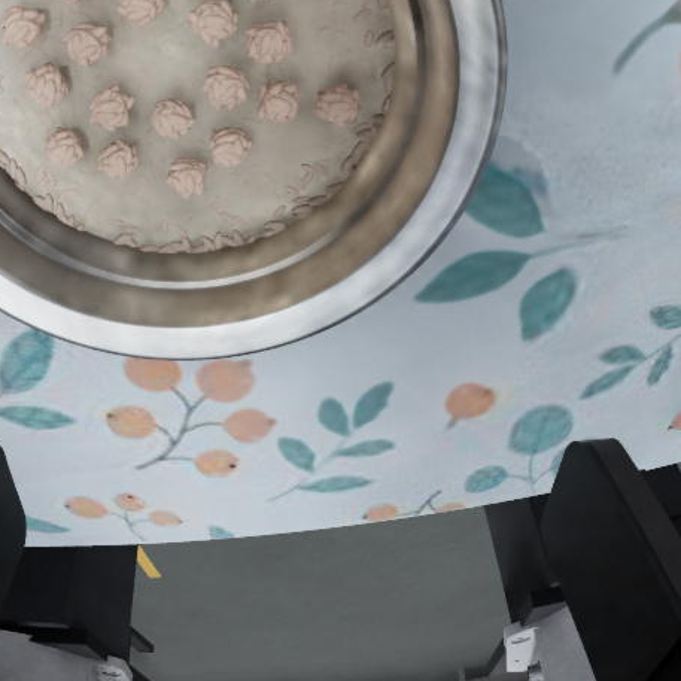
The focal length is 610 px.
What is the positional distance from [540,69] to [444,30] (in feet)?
0.179

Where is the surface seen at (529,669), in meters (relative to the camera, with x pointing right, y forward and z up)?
(0.159, 0.438, -0.267)

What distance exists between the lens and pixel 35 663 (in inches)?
15.20

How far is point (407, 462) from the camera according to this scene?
0.265 meters

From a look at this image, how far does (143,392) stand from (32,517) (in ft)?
0.410

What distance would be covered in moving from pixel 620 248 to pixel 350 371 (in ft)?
0.342

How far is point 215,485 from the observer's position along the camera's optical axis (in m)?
0.263

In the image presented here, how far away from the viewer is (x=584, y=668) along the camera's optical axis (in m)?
0.384

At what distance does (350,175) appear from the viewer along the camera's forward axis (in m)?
0.145

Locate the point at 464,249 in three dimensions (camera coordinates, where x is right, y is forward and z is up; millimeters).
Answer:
(39, 186, 28)

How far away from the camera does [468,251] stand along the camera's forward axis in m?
0.187

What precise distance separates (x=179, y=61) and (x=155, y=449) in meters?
0.165

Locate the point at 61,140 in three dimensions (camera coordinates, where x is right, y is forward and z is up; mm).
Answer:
(-63, 124, 46)

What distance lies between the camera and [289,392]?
8.83 inches

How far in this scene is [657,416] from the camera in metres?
0.266

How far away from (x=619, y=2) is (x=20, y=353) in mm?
219

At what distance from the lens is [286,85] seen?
125mm

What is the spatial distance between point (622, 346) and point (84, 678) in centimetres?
44.7
